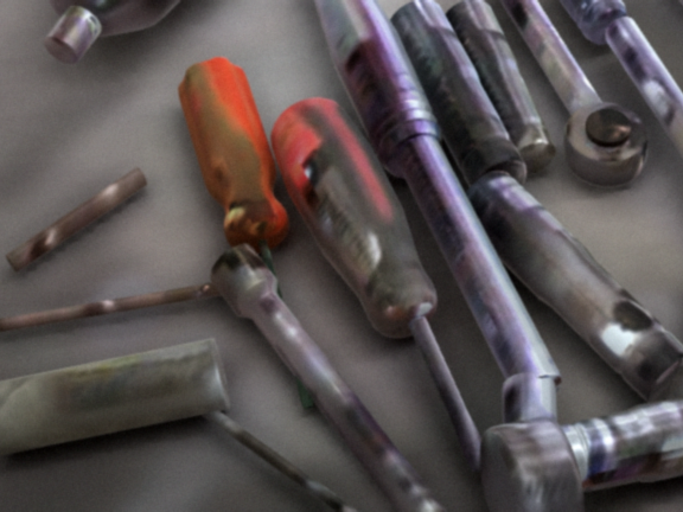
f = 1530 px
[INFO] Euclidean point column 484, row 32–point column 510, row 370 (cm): 13.8
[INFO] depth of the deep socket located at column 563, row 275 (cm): 47.3
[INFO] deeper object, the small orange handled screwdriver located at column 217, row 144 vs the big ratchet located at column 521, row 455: small orange handled screwdriver
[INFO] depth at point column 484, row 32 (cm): 53.1
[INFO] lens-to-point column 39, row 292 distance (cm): 51.7
